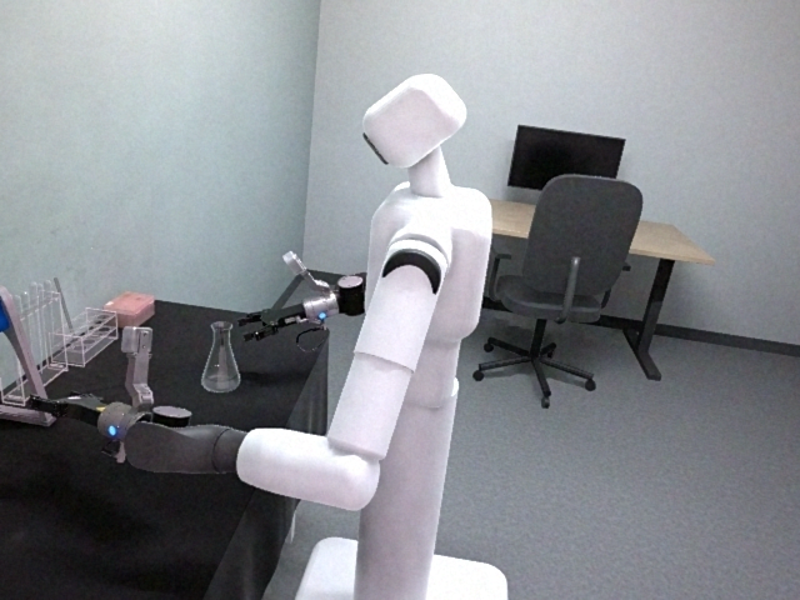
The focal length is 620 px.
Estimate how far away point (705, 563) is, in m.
2.115
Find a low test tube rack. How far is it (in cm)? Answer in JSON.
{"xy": [96, 319], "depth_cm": 149.3}
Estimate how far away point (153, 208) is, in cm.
185.9
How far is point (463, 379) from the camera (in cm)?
314.2
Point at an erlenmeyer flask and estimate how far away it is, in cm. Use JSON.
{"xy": [220, 353], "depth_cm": 136.0}
